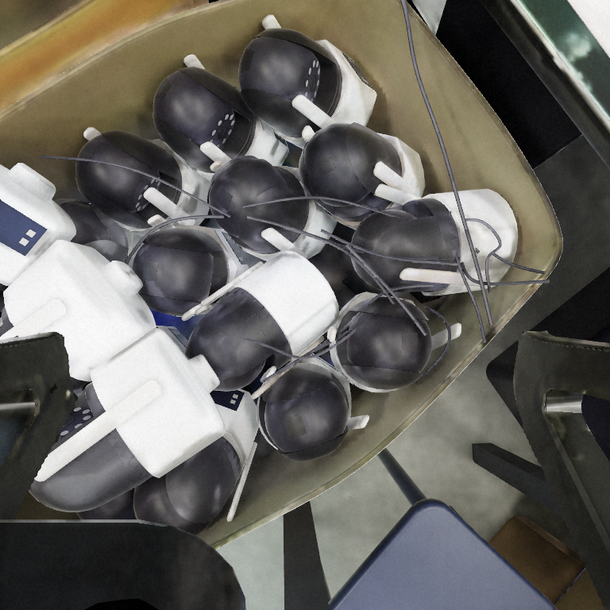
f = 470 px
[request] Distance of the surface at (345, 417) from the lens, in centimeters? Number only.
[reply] 56.3
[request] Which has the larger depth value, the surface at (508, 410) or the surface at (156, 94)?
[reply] surface at (508, 410)
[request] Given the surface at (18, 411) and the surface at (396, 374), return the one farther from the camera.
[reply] surface at (396, 374)
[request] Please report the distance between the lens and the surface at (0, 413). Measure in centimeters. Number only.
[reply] 8.5
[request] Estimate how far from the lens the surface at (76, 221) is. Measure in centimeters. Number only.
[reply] 59.9
